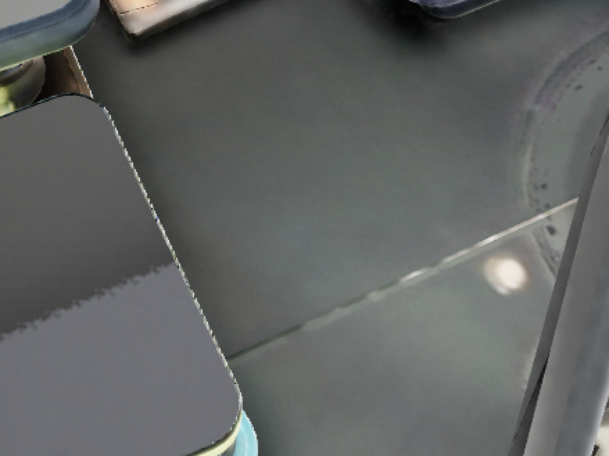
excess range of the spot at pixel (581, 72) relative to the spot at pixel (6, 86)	6 cm
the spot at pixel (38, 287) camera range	22 cm
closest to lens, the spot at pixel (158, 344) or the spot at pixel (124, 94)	the spot at pixel (158, 344)
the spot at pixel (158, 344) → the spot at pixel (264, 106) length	10 cm
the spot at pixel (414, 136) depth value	30 cm
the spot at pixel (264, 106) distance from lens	30 cm
